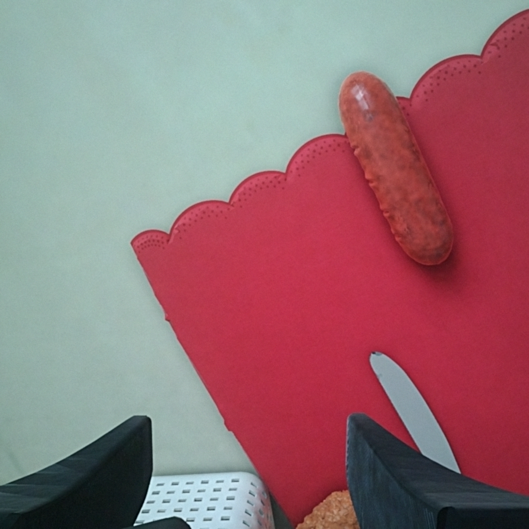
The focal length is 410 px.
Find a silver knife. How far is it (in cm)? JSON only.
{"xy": [404, 396], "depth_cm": 22.2}
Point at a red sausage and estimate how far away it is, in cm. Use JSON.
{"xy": [389, 130], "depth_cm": 17.3}
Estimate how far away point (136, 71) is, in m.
0.214
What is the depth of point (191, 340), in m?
0.233
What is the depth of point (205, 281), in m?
0.226
